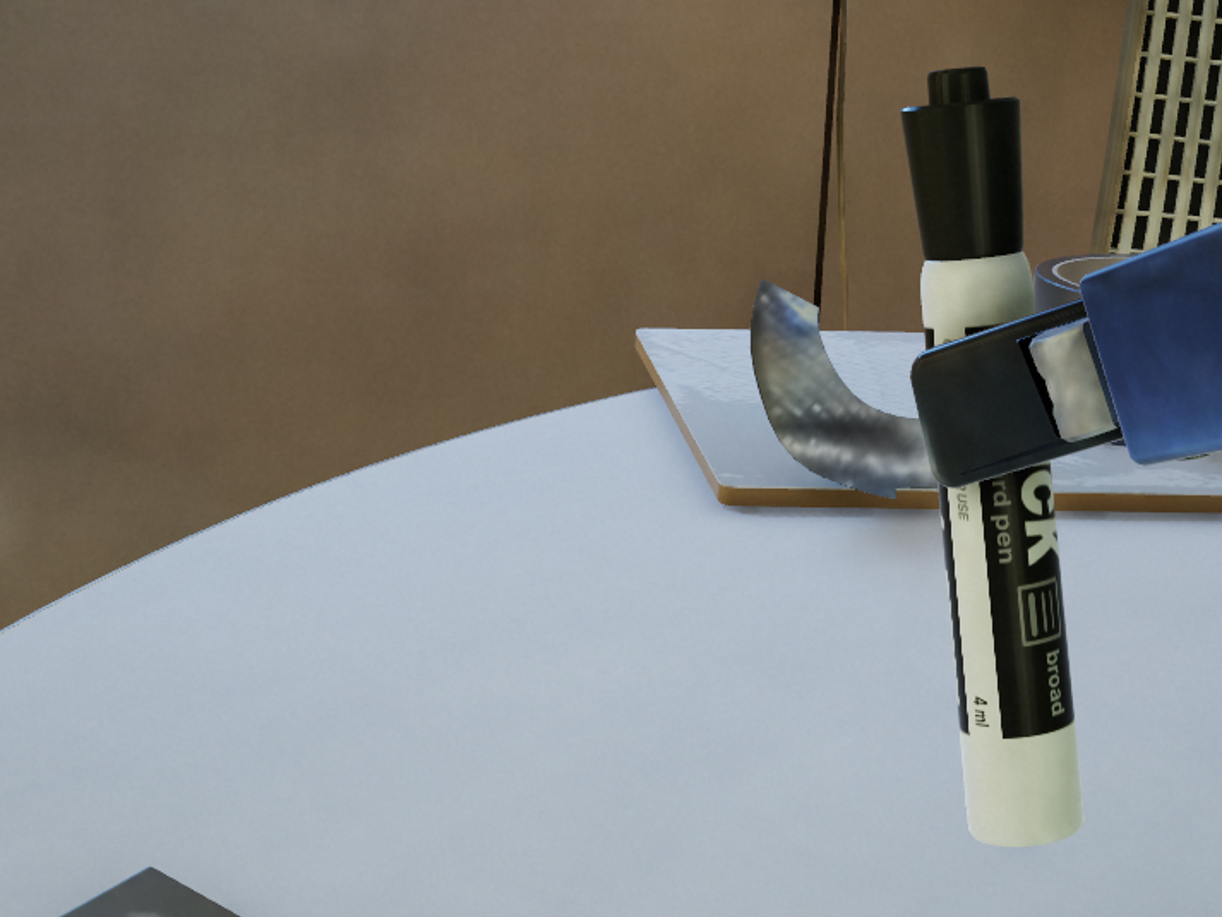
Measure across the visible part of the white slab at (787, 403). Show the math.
True size ≈ 6.4 cm
Edges: (787, 291), (787, 506)
Apparent size = 506 - 291 = 215 px
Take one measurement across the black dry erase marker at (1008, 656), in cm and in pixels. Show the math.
True size ≈ 1.8 cm
Edges: (953, 662), (1067, 651)
Apparent size = sqrt((1067 - 953)^2 + (662 - 651)^2) = 115 px
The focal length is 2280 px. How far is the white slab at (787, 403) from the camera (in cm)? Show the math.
Depth = focal length * true size / apparent size = 2280 * 6.4 / 215 = 67.9 cm
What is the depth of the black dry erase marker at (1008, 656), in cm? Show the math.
Depth = focal length * true size / apparent size = 2280 * 1.8 / 115 = 35.7 cm
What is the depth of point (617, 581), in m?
0.60
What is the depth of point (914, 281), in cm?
206.6
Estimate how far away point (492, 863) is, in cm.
43.5
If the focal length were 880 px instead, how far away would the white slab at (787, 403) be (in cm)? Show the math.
Depth = focal length * true size / apparent size = 880 * 6.4 / 215 = 26.2 cm
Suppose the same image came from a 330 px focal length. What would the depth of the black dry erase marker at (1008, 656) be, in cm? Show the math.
Depth = focal length * true size / apparent size = 330 * 1.8 / 115 = 5.2 cm
